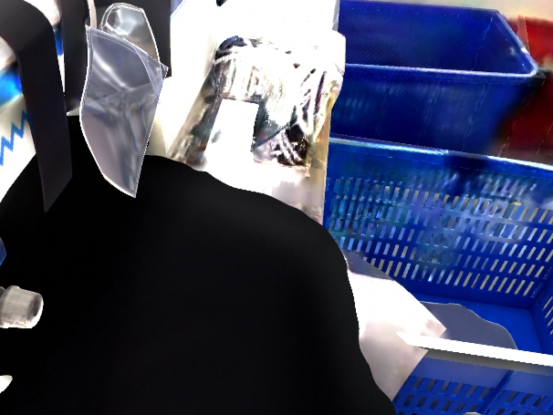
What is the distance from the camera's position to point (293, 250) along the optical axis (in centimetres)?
41.7

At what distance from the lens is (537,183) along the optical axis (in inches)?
44.36

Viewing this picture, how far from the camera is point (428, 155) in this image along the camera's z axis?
110.7 cm

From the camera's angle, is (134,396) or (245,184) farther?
(245,184)

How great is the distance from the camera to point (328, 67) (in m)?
0.664

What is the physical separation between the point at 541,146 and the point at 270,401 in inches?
69.99

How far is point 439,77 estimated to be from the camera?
155.1 cm

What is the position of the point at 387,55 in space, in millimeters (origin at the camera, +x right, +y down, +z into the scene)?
(383, -527, 1958)

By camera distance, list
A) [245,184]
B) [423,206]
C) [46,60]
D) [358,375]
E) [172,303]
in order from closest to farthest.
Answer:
[46,60], [172,303], [358,375], [245,184], [423,206]

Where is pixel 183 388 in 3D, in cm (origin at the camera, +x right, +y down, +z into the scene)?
(-5.7, 11.0, 34.6)

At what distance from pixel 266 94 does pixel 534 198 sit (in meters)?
0.769

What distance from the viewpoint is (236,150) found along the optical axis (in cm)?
54.6

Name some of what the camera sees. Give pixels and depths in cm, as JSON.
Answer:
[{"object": "small cylindrical knob", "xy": [26, 309], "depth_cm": 25.9}, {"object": "blue plastic crate", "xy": [503, 378], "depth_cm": 83.5}, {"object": "translucent curved sheet", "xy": [129, 77], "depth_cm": 30.0}]

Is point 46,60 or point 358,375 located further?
point 358,375

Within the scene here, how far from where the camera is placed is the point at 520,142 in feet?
6.170

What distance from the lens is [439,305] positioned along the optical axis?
3.767 ft

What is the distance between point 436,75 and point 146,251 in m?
1.331

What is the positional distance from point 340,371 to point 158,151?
10.17 inches
